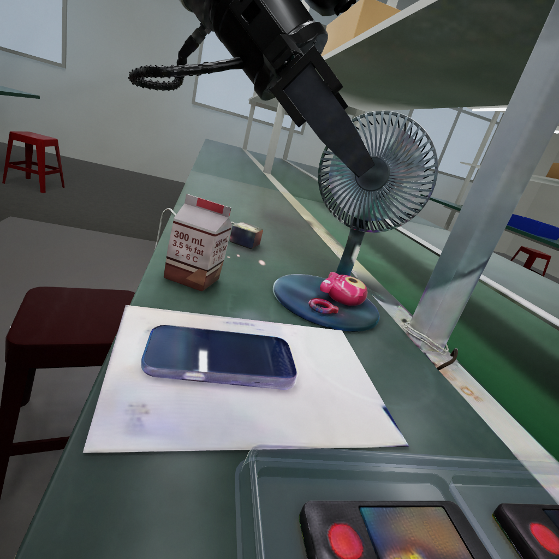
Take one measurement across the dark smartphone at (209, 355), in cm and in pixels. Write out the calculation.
Real size ≈ 15.6 cm
Edge pixels: (144, 349), (296, 364)
Apparent size = √((296 - 144)² + (364 - 349)²) = 153 px
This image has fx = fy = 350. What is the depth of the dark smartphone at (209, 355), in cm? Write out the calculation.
Distance = focal length × real size / apparent size = 350 × 15.6 / 153 = 35.7 cm
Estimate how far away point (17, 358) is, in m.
0.75
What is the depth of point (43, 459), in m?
0.99
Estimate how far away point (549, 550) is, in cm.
24.9
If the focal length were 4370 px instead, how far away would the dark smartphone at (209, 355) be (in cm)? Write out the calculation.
Distance = focal length × real size / apparent size = 4370 × 15.6 / 153 = 445.6 cm
